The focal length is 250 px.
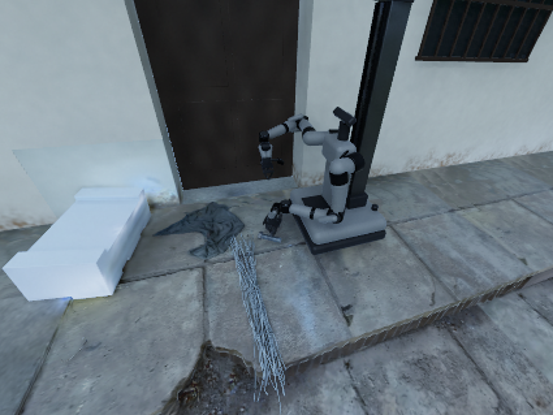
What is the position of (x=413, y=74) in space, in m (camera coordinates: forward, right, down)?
(1.638, 0.999, -0.965)

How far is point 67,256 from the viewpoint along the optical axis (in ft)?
3.987

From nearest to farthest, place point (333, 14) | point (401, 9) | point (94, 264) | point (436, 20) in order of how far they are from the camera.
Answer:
point (401, 9) < point (94, 264) < point (333, 14) < point (436, 20)

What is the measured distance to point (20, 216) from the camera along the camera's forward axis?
1.667 meters

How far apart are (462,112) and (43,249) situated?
115.11 inches

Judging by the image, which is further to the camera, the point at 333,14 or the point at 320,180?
the point at 320,180

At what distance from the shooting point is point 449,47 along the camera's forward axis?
5.139 ft

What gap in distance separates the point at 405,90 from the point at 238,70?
1197 mm

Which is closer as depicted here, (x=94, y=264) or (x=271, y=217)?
(x=94, y=264)

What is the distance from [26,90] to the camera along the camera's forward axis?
1.285 metres

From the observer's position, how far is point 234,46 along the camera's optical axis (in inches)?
59.73

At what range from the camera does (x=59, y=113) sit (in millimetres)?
1371

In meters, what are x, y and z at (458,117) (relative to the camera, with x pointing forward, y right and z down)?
(1.970, 1.612, -0.797)

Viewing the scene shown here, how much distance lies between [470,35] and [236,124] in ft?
5.845

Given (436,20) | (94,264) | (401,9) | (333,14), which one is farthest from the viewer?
(436,20)

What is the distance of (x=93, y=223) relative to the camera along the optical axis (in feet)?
4.715

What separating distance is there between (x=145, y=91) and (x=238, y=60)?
1.928 feet

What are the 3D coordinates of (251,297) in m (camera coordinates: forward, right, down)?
(1.285, -0.101, 0.428)

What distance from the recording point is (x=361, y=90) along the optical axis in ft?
3.734

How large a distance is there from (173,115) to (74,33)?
596 millimetres

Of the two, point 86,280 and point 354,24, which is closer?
point 86,280

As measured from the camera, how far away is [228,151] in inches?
76.41

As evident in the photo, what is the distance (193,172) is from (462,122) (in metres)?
2.343
